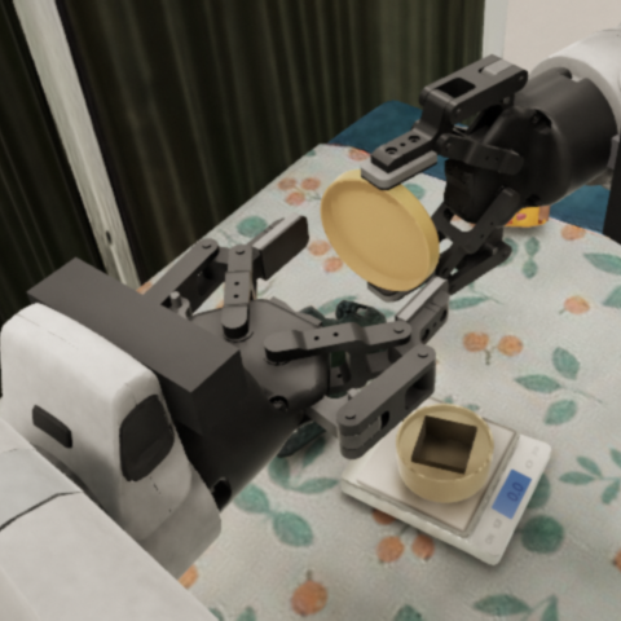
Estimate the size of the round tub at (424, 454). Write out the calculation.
True size ≈ 7.2 cm
Edge pixels: (445, 403), (445, 503)
Apparent size = 503 − 403 = 100 px
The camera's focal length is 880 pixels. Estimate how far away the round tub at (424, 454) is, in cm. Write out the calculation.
Distance from the camera = focal length × true size ÷ apparent size = 880 × 7.2 ÷ 100 = 63.4 cm
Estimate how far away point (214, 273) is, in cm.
46.9
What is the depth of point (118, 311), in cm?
33.6
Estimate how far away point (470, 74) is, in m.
0.48
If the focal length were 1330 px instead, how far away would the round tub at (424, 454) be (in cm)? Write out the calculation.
Distance from the camera = focal length × true size ÷ apparent size = 1330 × 7.2 ÷ 100 = 95.8 cm
